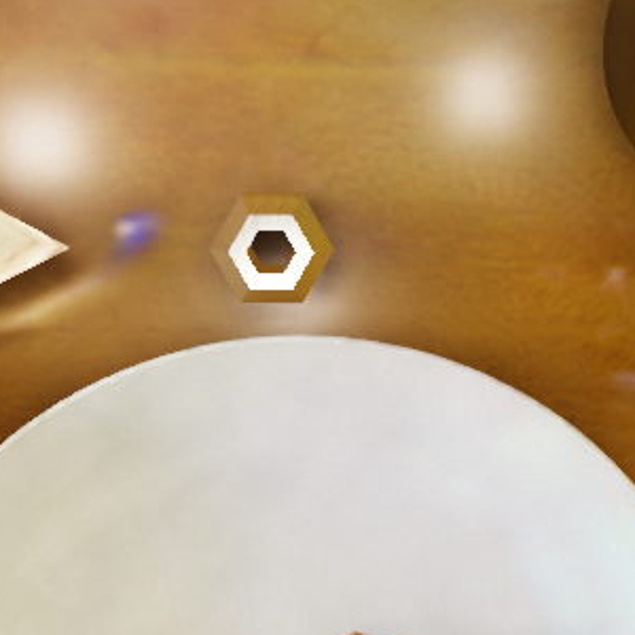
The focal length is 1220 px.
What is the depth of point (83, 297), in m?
0.312
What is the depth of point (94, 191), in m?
0.308
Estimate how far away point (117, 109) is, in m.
0.305
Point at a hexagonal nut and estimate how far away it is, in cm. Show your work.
Pixel: (240, 257)
Endpoints: (241, 300), (303, 195)
Size in the image = sqrt((303 - 241)**2 + (300 - 195)**2) = 122 px
True size ~ 2.9 cm
Depth = focal length * true size / size in the image = 1220 * 2.9 / 122 = 29.0 cm
